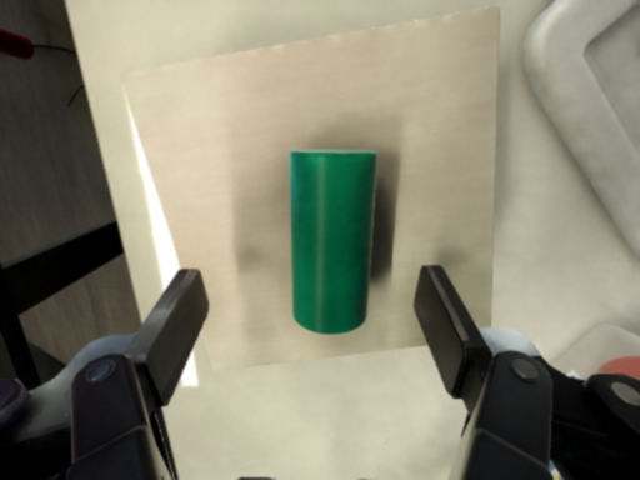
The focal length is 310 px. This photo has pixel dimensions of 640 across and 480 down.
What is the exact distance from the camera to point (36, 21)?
89.0cm

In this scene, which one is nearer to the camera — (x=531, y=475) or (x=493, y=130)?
(x=531, y=475)

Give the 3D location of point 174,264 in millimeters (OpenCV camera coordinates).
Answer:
(-95, 16, 200)

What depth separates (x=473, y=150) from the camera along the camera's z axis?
0.12 meters

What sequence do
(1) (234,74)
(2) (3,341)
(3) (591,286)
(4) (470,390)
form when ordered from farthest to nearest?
(2) (3,341)
(3) (591,286)
(1) (234,74)
(4) (470,390)

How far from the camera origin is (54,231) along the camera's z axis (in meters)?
1.09

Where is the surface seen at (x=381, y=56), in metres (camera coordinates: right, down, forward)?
(0.021, -0.063, 0.105)

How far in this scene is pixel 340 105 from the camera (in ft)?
0.36

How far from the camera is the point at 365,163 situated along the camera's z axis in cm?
9.2

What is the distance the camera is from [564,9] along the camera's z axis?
0.473 ft

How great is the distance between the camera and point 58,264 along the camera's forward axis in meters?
0.39

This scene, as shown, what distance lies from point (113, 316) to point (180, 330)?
54.37 inches

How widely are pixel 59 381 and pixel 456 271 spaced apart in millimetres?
134

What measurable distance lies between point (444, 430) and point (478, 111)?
243mm

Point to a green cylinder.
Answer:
[343,209]

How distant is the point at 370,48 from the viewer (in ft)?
0.34

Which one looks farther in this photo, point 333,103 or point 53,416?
point 333,103

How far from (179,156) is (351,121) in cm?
6.6
